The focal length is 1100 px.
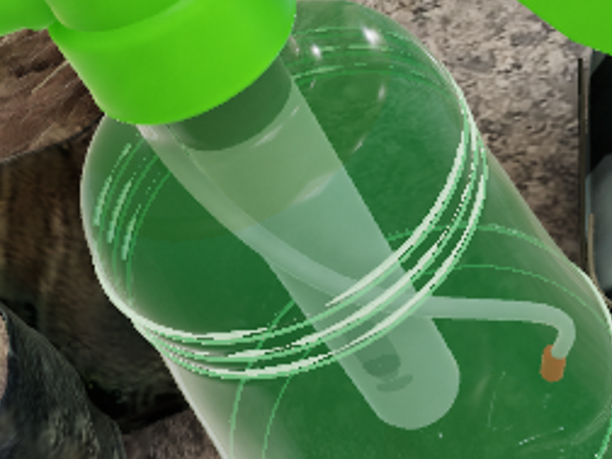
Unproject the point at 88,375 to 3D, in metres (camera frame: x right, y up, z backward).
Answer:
(-0.075, -0.050, -0.396)

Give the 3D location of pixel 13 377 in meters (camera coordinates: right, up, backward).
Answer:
(-0.088, -0.044, -0.347)

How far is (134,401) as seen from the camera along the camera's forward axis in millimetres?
401

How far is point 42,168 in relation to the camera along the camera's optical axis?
363 mm

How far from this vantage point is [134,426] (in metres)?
0.41

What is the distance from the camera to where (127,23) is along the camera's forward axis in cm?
18.9

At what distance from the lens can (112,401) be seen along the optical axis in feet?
1.31

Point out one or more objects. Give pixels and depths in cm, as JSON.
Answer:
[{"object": "green sprayer bottle", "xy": [358, 406], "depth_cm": 23.0}]

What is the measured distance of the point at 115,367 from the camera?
393 millimetres

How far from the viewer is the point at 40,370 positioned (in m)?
0.37

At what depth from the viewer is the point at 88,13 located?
189 millimetres

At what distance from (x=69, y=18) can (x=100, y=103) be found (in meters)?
0.02

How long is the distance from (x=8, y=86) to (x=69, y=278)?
75mm
